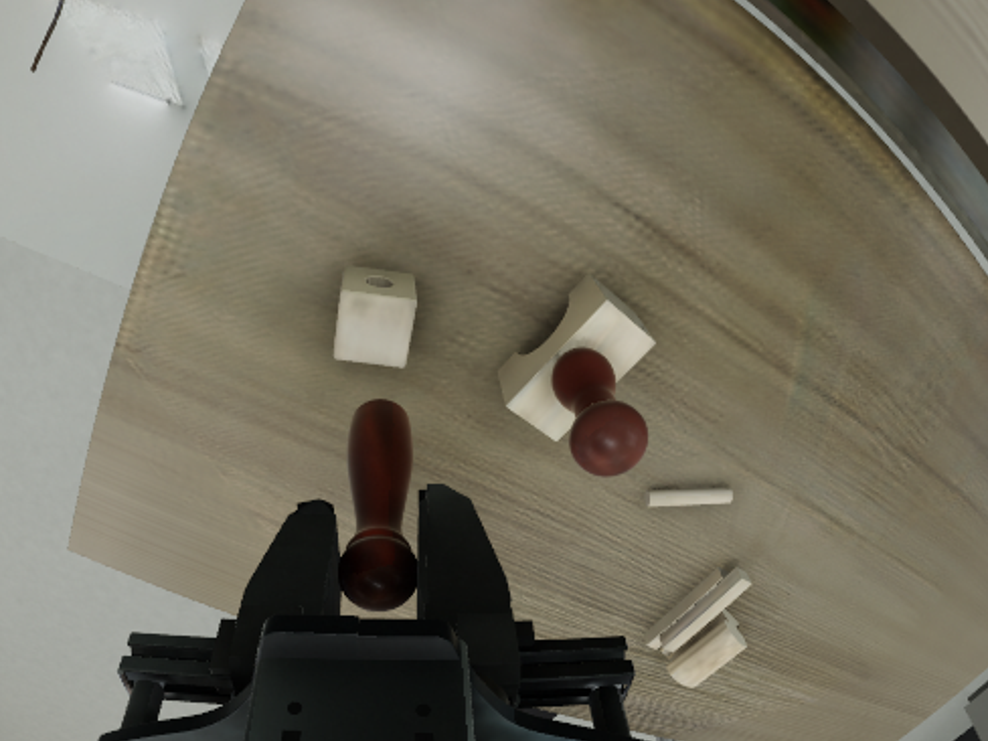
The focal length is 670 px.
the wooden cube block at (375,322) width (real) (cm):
2.8
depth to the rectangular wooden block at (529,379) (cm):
26.1
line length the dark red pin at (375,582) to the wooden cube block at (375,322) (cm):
13.0
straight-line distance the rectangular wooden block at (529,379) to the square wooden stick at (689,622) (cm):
20.8
